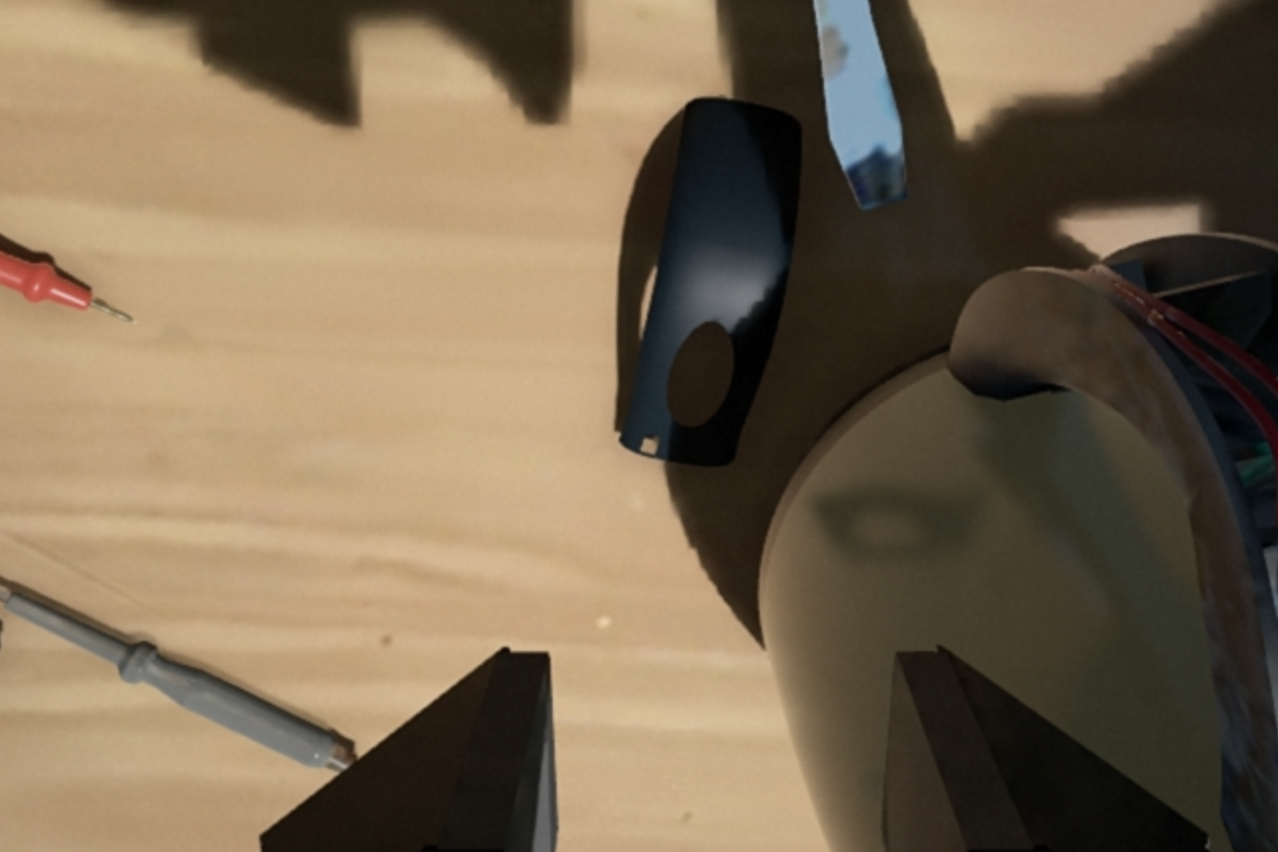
less depth (the dark red wires near (1244, 398) vs the black curved handle near (710, 274)):
The dark red wires
closest to lens, the grey screwdriver or the paint brush:
The paint brush
the black curved handle near (710, 274) width (real):
0.032 m
the black curved handle near (710, 274) actual length:
0.098 m
